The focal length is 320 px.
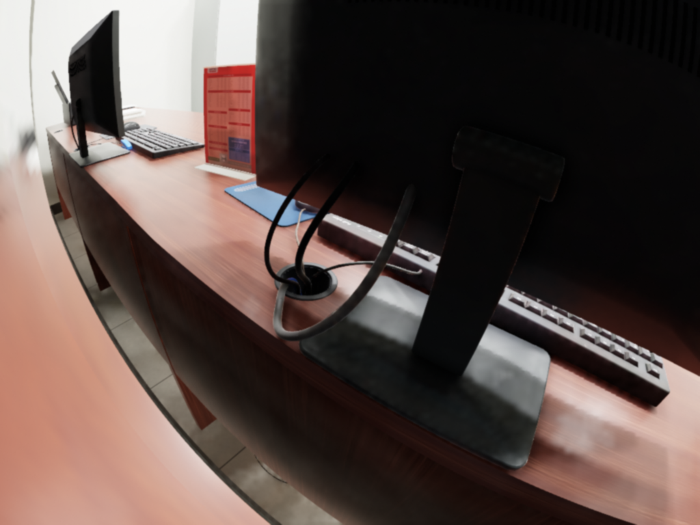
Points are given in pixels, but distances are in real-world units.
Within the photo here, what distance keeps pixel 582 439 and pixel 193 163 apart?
78.9 centimetres

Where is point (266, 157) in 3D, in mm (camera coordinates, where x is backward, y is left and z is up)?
(-298, 82, 102)

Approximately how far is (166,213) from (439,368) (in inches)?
16.51

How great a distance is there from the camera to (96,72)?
46.9 cm

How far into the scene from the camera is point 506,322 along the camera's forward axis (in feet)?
0.92

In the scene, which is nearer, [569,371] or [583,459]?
[583,459]

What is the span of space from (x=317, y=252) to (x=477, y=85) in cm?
26.3

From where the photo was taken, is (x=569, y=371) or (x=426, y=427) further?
(x=569, y=371)

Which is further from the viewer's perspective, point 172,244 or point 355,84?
point 172,244

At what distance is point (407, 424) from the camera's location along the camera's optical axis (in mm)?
202

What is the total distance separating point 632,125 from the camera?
4.25 inches

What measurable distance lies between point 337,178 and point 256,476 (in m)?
0.89

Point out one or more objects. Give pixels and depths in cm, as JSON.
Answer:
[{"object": "thick black cable", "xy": [349, 173], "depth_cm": 21.8}, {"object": "thick grey cable", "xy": [408, 199], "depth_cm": 20.1}]

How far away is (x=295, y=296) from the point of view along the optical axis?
300mm

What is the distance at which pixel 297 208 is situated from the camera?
0.47 m

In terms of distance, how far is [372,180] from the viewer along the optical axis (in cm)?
21.8

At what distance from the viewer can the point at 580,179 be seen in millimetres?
138

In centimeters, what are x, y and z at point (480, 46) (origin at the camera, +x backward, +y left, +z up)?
(-13.8, -7.1, 11.6)
